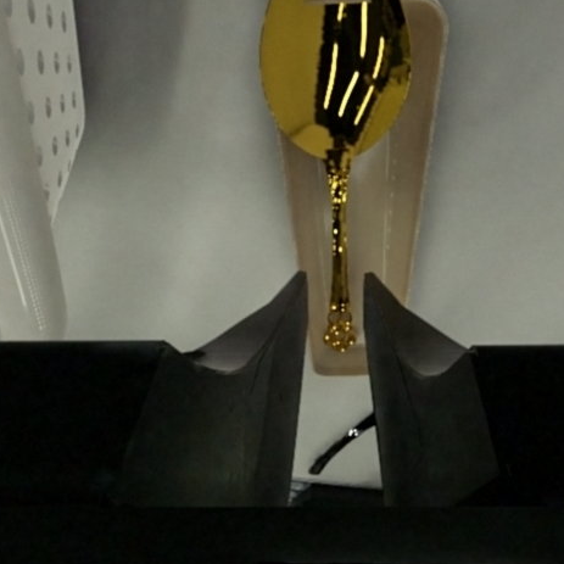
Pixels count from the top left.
**Depth-wise, which is further back, the spot at (55, 12) or the gold utensil located at (330, 96)?**
The gold utensil located at (330, 96)

**The spot at (289, 306) or the spot at (390, 368): which one is farther away from the camera?**
The spot at (289, 306)

**Does the spot at (283, 89) lie farther from the camera than the spot at (391, 10)? Reply YES or NO.**
YES

**From the spot at (308, 42), how far is the gold utensil located at (330, 96)? Roughly is fine. Say it as you would aloud.**
Two centimetres

**Next, the distance between the spot at (435, 66) and the spot at (289, 306). Roughly is fine. Say it as you would aloud.**
Eight centimetres

**Would you say the spot at (435, 66) lies more than 20 centimetres from where the camera is? Reply YES or NO.**
NO

**What is the depth value of the spot at (308, 42)? Roughly is fine. Say it as you would aloud.**
Eleven centimetres

